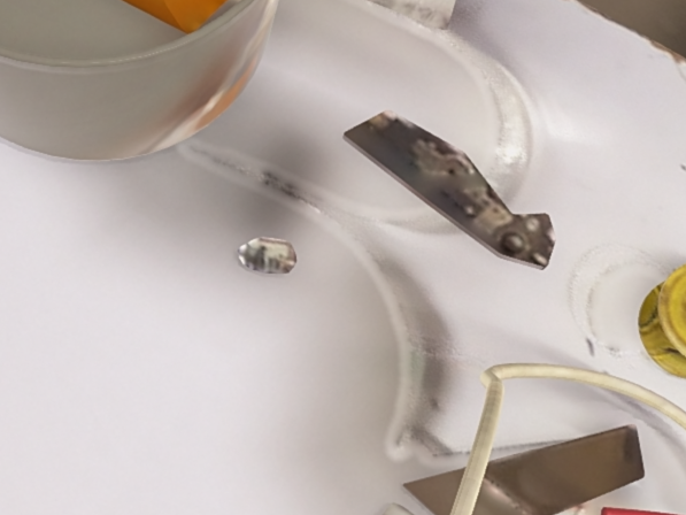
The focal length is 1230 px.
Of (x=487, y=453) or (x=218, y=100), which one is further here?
(x=218, y=100)

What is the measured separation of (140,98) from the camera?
0.316 metres

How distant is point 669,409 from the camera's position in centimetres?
33.6

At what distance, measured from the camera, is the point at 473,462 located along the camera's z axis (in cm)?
24.6

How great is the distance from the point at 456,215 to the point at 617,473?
3.41 inches

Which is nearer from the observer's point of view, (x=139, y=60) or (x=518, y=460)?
(x=139, y=60)

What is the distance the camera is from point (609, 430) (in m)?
0.344

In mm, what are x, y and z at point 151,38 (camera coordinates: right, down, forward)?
(-50, -57, 318)

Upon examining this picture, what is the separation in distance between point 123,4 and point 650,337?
0.178 metres

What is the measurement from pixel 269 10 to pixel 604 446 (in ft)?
0.498

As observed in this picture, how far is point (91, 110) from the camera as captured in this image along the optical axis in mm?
317

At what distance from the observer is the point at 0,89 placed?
1.022 feet

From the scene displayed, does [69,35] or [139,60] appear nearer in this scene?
[139,60]

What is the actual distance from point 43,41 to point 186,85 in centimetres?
3.8

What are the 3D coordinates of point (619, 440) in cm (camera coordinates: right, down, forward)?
(7.7, 5.1, 34.4)

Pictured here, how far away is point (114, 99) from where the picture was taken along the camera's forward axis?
31.2 cm

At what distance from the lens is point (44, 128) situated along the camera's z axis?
0.331 meters
